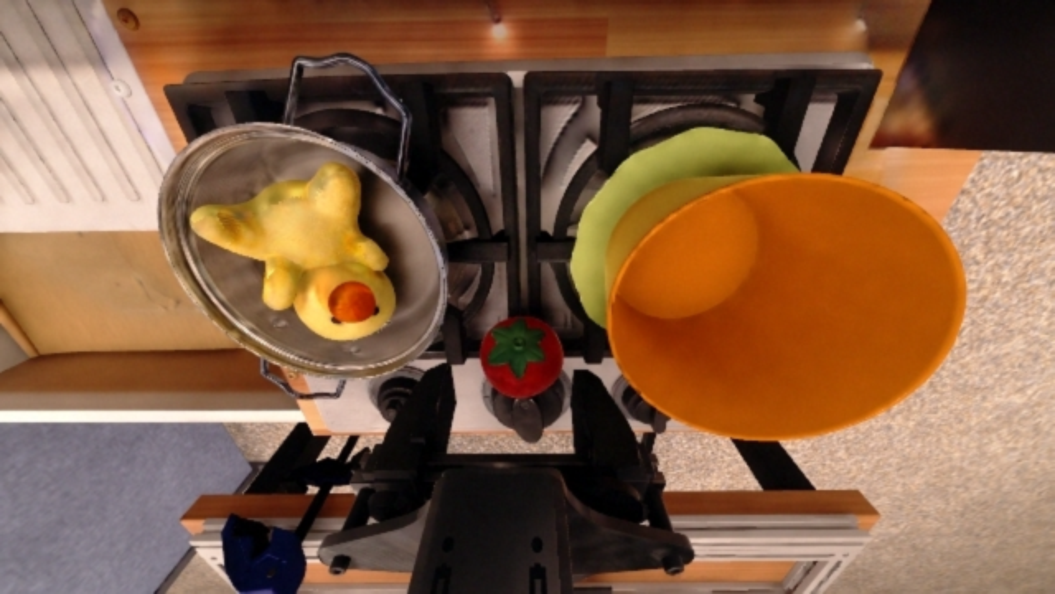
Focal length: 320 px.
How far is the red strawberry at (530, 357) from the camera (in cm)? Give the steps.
True size ≈ 3.9 cm
Edges: (480, 357), (563, 357)
Size in the image = 563 − 480 = 83 px
Depth = focal length × true size ÷ size in the image = 320 × 3.9 ÷ 83 = 15.0 cm
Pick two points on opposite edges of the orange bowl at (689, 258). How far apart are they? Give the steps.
True size ≈ 8.0 cm
Edges: (785, 173), (785, 440)
Size in the image = 440 − 173 = 267 px
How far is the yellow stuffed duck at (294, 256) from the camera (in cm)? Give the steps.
True size ≈ 5.7 cm
Edges: (270, 186), (322, 336)
Size in the image = √((322 − 270)² + (336 − 186)²) = 159 px
Depth = focal length × true size ÷ size in the image = 320 × 5.7 ÷ 159 = 11.5 cm
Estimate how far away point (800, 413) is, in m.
0.103
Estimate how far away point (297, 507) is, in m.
0.316
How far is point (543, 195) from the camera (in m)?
0.153
